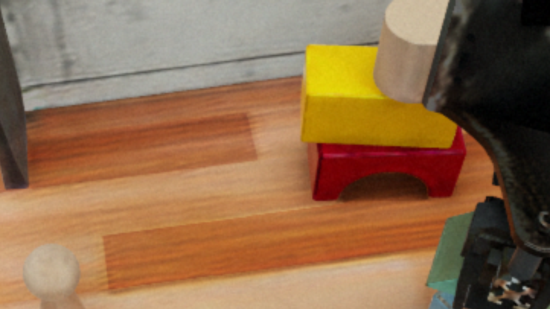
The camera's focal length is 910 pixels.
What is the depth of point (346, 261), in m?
0.38
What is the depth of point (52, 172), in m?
0.41
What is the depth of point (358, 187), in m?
0.40
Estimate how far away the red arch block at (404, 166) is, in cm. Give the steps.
True span ≈ 6.3 cm
Opposite edges: (309, 178), (464, 159)
Apparent span = √((464 - 309)² + (178 - 159)²) = 156 px
Distance from the camera = focal length · true span / apparent span = 910 · 6.3 / 156 = 36.8 cm
